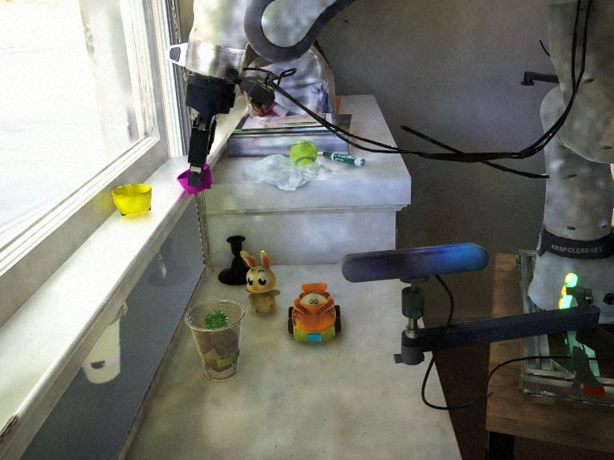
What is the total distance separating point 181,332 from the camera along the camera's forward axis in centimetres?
109.5

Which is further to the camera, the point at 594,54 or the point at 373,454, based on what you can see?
the point at 594,54

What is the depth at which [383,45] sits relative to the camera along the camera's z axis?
2149 millimetres

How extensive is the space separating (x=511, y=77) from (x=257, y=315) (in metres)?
1.54

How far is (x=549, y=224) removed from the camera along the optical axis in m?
1.02

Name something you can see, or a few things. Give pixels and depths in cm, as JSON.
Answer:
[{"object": "yellow cup", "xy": [128, 200], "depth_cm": 84.0}, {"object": "purple container", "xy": [184, 176], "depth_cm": 98.5}, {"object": "white plastic bag", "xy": [272, 170], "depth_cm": 128.6}, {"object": "yellow bunny toy", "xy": [265, 292], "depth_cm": 112.3}, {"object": "orange tiger toy car", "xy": [305, 318], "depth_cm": 102.8}]

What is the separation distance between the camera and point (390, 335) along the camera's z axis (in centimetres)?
105.0

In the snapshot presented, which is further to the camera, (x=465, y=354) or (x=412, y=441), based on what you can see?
(x=465, y=354)

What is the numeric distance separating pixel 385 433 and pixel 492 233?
1753 millimetres

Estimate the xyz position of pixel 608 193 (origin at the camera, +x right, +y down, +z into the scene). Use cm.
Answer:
(50.4, -6.1, 96.7)

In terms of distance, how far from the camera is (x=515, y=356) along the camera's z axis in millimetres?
1021

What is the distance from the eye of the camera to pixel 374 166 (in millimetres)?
1313

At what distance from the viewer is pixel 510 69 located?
216.4 centimetres

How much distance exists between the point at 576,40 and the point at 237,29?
0.52 meters

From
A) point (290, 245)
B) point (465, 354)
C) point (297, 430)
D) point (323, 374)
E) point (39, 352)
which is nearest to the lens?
point (39, 352)

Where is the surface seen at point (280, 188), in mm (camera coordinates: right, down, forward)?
(-58, -89, 1246)

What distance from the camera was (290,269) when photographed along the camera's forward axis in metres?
1.32

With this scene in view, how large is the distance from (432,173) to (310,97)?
3.076 feet
